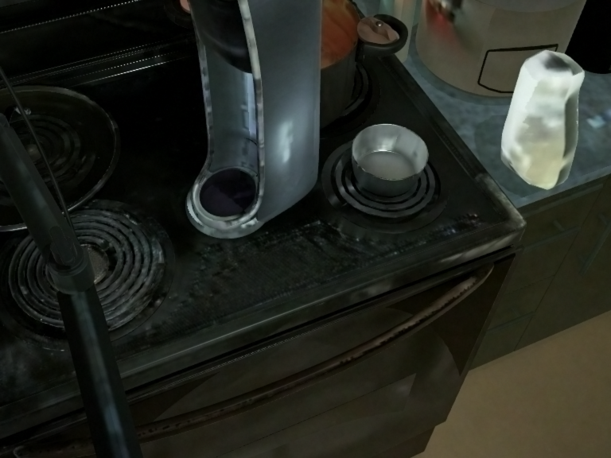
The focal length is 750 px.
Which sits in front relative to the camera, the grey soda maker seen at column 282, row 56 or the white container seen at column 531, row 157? The grey soda maker is closer.
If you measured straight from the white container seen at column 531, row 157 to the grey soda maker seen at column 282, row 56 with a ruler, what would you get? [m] They're about 0.438 m apart.
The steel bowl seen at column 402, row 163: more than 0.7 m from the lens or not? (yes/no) Yes.
